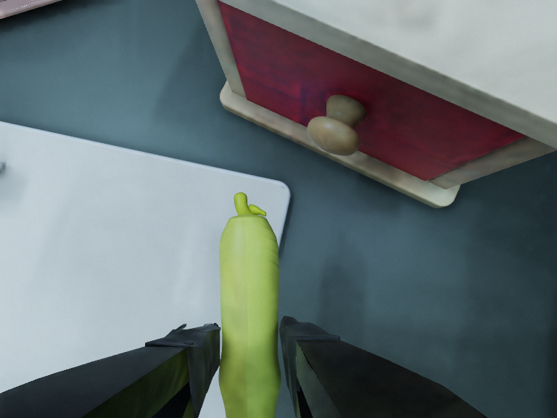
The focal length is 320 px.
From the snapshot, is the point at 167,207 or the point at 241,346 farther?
the point at 167,207

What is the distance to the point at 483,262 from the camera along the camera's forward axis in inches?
7.20

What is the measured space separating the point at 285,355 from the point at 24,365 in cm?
16.9

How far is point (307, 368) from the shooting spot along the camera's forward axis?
0.220ft

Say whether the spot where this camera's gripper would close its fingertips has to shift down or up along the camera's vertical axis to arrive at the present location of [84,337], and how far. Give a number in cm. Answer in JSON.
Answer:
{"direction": "down", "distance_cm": 2.8}

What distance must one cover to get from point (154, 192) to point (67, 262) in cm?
6.4

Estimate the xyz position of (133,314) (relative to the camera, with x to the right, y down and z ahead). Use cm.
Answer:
(-8.2, 6.0, 17.9)

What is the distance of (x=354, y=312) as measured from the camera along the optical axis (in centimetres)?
18.2

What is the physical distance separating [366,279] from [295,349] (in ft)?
0.352

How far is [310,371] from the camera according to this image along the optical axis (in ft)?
0.211

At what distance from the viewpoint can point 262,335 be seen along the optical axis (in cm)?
10.3

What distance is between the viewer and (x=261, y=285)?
0.104m

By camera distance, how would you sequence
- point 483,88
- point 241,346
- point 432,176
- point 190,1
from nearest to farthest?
point 483,88, point 241,346, point 432,176, point 190,1

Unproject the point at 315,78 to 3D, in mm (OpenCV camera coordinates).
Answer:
(15, -53, 129)

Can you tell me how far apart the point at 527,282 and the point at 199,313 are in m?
0.188

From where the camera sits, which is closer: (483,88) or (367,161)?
(483,88)

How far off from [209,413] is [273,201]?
12.1 cm

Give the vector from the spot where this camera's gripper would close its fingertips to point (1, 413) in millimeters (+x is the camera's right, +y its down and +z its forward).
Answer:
(-30, -14, -70)

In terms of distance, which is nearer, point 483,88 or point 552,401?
point 483,88

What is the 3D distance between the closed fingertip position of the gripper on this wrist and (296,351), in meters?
0.036

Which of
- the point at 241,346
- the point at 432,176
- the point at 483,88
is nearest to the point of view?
the point at 483,88

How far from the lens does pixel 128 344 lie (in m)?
0.178

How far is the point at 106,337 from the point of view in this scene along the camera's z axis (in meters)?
0.178

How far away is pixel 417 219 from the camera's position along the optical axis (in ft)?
0.613

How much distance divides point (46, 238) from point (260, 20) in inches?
6.76

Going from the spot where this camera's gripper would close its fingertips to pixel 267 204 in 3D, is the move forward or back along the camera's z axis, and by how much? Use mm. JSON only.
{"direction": "forward", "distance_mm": 69}

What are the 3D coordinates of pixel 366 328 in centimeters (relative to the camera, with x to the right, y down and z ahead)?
(5.0, 6.8, 18.1)
